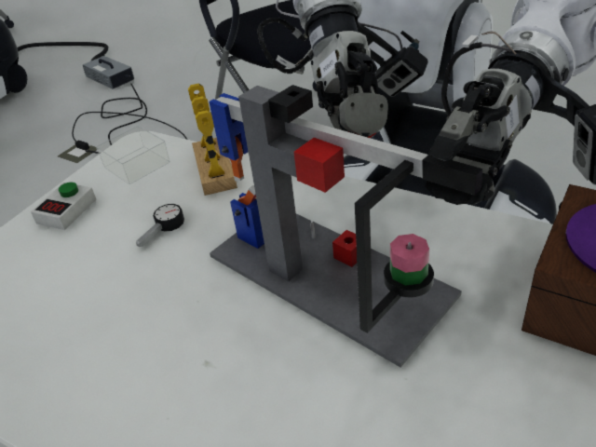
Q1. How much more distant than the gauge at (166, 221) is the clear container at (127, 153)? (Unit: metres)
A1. approximately 0.194 meters

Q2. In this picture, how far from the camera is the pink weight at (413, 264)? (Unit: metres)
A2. approximately 0.635 meters

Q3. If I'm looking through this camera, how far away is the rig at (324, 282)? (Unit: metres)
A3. approximately 0.782 meters

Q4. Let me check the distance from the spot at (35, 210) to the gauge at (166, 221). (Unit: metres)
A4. approximately 0.223 meters

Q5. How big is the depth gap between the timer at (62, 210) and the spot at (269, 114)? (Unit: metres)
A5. approximately 0.301 meters

